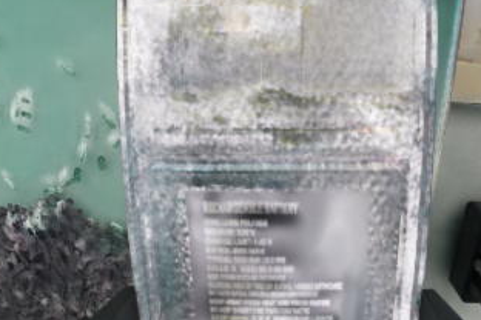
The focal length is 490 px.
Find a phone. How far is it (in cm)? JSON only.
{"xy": [228, 211], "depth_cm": 11.4}
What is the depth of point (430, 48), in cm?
10.9
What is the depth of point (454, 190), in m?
0.796
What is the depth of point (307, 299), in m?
0.117
